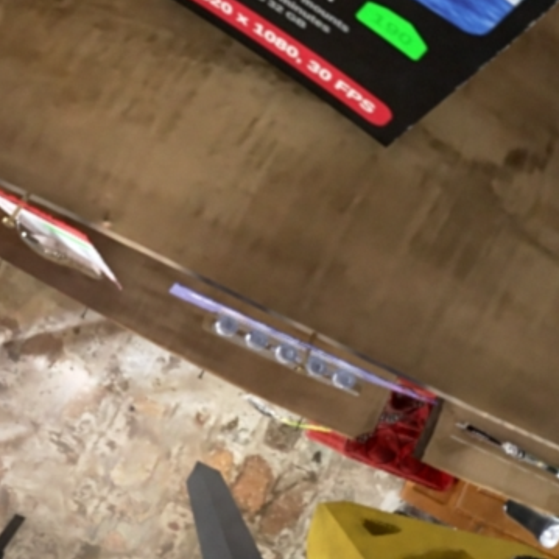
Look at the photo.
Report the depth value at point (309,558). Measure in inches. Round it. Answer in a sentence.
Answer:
Point (309,558) sits about 4 inches away.
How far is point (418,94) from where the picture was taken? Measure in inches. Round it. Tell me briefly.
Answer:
Approximately 7 inches.
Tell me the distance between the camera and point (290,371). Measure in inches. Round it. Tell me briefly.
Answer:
About 24 inches from the camera.
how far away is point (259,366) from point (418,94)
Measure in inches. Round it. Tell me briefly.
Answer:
Estimated: 18 inches.
